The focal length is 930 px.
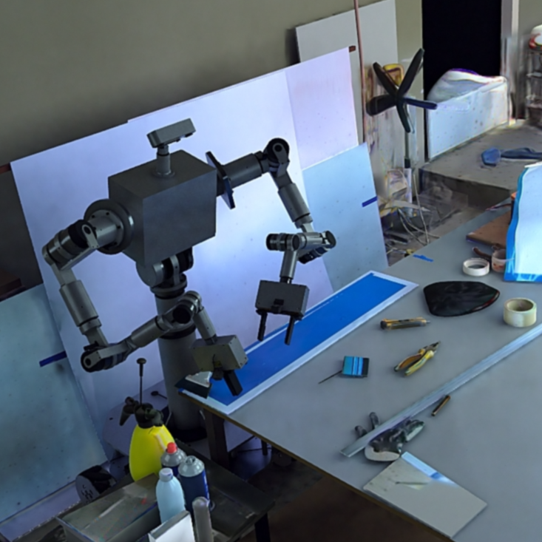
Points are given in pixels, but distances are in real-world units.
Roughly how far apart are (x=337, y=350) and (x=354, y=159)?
1726mm

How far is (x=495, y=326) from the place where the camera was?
9.244ft

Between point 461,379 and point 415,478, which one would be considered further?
point 461,379

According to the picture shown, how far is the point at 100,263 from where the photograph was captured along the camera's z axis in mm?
3455

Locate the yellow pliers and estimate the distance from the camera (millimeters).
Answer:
(419, 364), 2644 millimeters

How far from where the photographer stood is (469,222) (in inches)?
138.07

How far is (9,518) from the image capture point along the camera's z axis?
3362 mm

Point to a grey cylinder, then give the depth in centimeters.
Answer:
(208, 537), 229.4 centimeters

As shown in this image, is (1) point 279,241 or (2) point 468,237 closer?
(1) point 279,241

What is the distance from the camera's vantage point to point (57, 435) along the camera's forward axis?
3.435 metres

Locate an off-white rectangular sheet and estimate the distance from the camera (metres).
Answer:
(429, 498), 2.153 metres

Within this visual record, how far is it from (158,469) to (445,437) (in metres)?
0.761

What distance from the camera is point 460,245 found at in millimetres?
3339

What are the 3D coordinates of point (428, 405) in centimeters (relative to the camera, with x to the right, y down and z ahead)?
(41.8, 35.7, 246.8)

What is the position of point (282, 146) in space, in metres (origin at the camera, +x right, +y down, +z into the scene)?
(0.035, -0.398, 2.961)

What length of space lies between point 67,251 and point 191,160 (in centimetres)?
56.4

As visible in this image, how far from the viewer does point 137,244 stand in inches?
110.44

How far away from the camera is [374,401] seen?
2.528 meters

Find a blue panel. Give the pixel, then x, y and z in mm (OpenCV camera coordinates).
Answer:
[350, 313], at (254, 134, 2960)

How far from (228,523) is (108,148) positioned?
5.137ft

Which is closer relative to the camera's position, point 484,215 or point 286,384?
point 286,384
